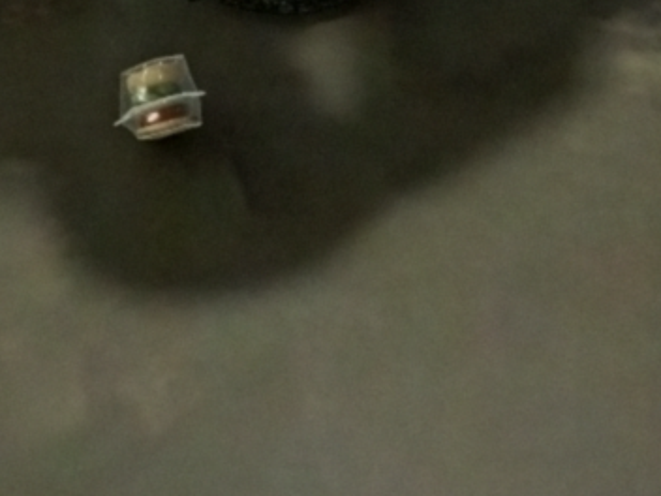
* **real distance the burger at (173, 106) to point (348, 371):** 0.136 m
* **the burger at (173, 106) z distance from camera:** 0.405 m
* **point (498, 367) depth (from camera):** 0.362 m
* **farther object (point (83, 352) | point (100, 85)):** point (100, 85)
* **viewer distance to point (628, 416):** 0.353 m
* **point (348, 371) z distance from camera:** 0.355 m
